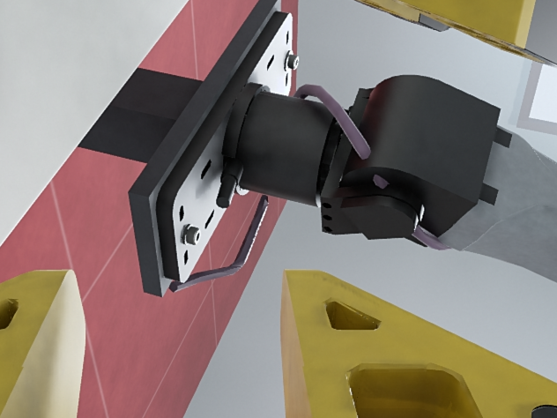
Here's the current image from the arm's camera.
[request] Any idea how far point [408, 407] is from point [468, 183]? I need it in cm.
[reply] 37.6 cm
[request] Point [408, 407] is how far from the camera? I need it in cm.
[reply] 8.9 cm
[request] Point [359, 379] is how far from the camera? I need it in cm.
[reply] 8.5 cm
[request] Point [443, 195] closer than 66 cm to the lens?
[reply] yes
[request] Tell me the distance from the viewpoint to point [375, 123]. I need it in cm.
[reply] 47.1 cm
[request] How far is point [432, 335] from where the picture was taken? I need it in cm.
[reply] 8.9 cm
